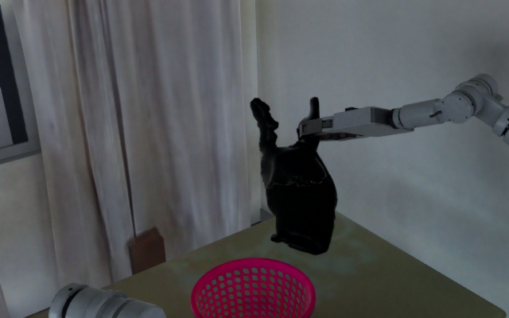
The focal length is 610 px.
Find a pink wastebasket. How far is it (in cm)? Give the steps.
Position in the image: (263, 309)
Endpoints: (193, 287), (314, 287)
Size in the image = 314 - 193 = 121 px
Actual size: about 27.6 cm
Depth = focal length * actual size / size in the image = 610 * 27.6 / 121 = 139.1 cm
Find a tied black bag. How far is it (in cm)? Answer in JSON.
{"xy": [293, 199], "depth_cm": 168.5}
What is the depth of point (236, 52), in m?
2.71
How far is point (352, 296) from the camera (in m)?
1.75
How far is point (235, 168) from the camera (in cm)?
288.4
